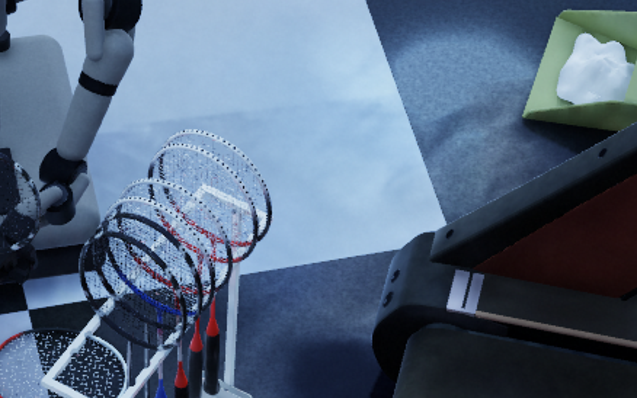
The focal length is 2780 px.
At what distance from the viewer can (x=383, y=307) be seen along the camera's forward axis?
4769 mm

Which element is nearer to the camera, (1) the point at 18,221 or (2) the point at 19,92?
(1) the point at 18,221

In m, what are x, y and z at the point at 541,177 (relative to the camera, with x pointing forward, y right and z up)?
(4.610, 0.370, 0.035)

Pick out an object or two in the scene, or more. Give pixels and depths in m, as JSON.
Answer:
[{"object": "black racket", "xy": [6, 159], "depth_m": 4.200}, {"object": "green long-handled dustpan", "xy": [629, 29], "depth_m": 5.482}]

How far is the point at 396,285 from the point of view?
4.769 m

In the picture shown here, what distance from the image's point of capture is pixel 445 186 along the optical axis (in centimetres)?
525.3

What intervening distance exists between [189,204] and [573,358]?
0.759 metres

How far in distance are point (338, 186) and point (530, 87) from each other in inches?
18.24

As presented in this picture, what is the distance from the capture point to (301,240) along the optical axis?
16.891 feet

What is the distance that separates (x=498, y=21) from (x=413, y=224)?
559 millimetres

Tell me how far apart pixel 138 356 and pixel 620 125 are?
42.14 inches

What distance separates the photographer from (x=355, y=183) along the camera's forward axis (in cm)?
524.3

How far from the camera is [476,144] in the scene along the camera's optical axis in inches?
209.64

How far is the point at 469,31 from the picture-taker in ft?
18.084

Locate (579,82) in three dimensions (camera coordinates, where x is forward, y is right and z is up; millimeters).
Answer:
(5394, 506, 227)

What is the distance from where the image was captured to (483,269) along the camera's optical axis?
15.513 ft
